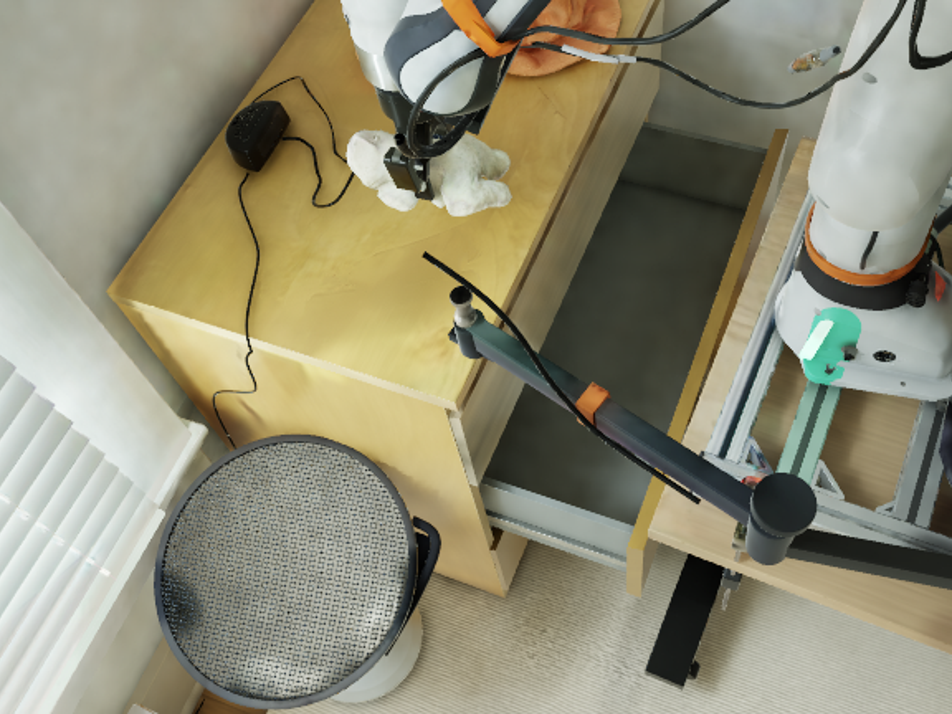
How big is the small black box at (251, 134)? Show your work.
Real span ≈ 10.2 cm
Edges: (234, 161), (275, 101)
Span in pixels = √((275 - 234)² + (161 - 101)²) = 73 px
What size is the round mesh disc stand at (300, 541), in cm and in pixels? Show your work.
Real span ≈ 37.5 cm
Edges: (266, 708), (322, 436)
Span in pixels = √((322 - 266)² + (708 - 436)²) = 278 px
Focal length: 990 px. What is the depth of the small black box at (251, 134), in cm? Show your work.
Distance = focal length · real span / span in pixels = 990 · 10.2 / 73 = 138.3 cm
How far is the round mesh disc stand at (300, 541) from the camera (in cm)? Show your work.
Distance = focal length · real span / span in pixels = 990 · 37.5 / 278 = 133.5 cm
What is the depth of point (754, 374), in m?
1.124
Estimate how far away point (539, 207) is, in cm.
127.8
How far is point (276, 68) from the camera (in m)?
1.457
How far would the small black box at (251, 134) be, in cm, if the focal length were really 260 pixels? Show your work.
Distance = focal length · real span / span in pixels = 260 · 10.2 / 73 = 36.3 cm
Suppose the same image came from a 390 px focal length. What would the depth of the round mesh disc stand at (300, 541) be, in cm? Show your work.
Distance = focal length · real span / span in pixels = 390 · 37.5 / 278 = 52.6 cm
